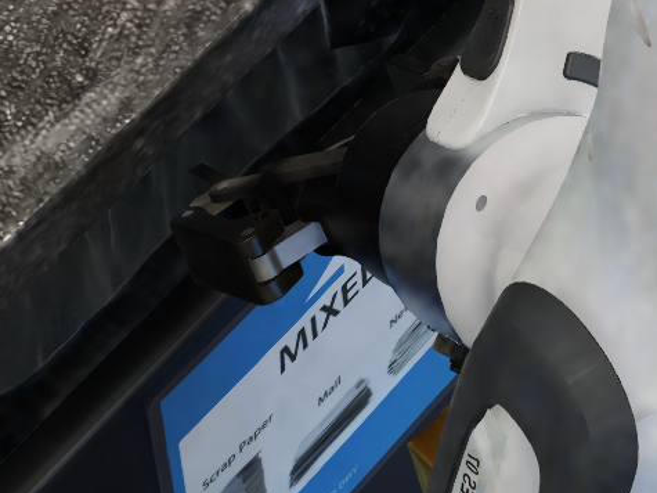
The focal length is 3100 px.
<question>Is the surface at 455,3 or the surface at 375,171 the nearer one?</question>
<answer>the surface at 375,171</answer>
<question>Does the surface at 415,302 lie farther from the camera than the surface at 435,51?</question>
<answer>nope</answer>
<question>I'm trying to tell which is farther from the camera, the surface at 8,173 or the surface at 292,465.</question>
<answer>the surface at 292,465</answer>
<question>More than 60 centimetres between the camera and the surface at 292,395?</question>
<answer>yep</answer>
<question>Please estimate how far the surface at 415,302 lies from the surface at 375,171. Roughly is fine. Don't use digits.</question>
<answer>six centimetres</answer>
